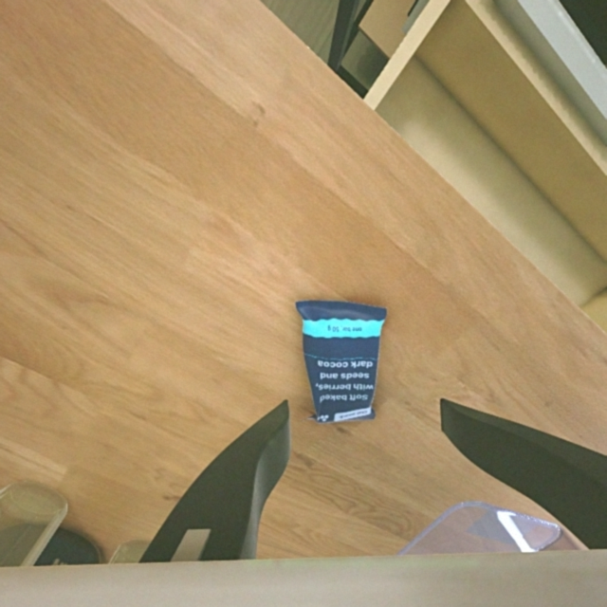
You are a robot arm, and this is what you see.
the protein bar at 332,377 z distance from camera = 19.8 centimeters
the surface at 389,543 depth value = 32.6 centimeters
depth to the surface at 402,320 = 19.6 centimeters
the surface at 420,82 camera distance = 28.7 centimeters
